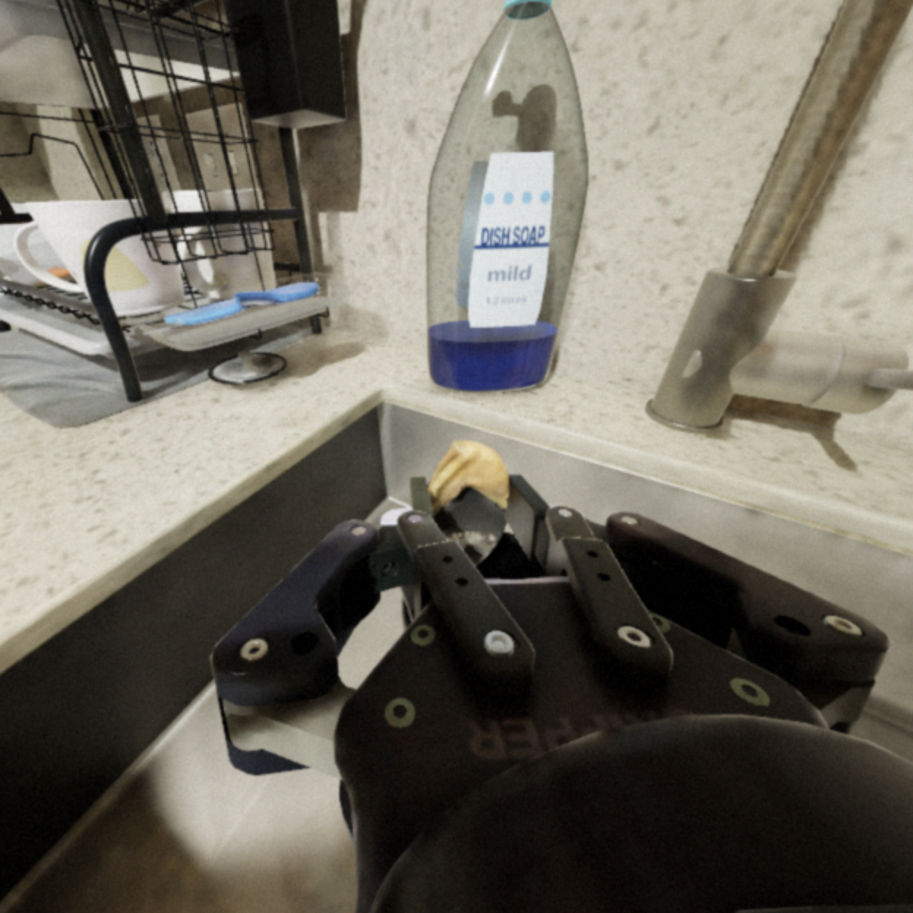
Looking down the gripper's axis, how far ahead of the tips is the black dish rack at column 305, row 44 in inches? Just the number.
8.6
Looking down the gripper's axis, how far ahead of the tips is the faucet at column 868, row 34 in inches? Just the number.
2.0
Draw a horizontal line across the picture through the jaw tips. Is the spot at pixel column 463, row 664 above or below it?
below
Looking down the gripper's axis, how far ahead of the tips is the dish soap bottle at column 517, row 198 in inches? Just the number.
5.5
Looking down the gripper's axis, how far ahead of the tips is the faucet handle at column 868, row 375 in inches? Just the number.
2.4
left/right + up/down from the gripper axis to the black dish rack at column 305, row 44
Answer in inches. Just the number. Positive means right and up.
[-4.1, 11.9]
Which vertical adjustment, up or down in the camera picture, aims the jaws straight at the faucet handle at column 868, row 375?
up
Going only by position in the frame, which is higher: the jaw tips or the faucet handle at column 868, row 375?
the faucet handle at column 868, row 375
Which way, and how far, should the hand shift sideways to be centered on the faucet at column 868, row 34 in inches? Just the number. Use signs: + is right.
7.6
